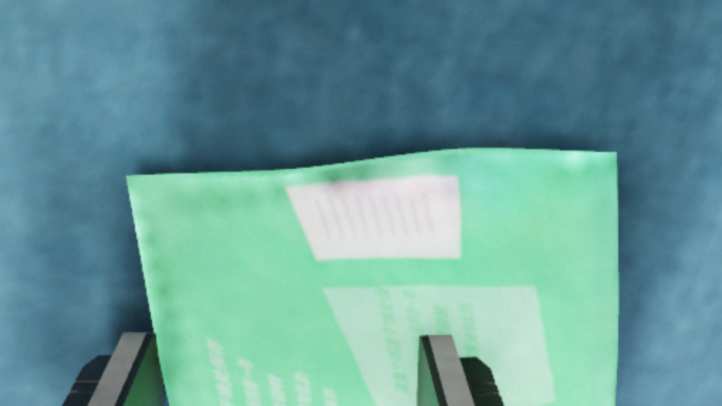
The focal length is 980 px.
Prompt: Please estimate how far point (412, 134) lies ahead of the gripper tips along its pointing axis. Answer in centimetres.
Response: Point (412, 134) is 0.7 cm ahead.

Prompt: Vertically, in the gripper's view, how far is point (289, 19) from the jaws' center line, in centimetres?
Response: Shift 7.5 cm up to line up.

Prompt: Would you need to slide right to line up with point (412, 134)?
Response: Yep

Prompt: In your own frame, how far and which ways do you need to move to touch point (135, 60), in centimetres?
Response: 2.9 cm to the left, 6.7 cm up and 0.7 cm forward to reach point (135, 60).

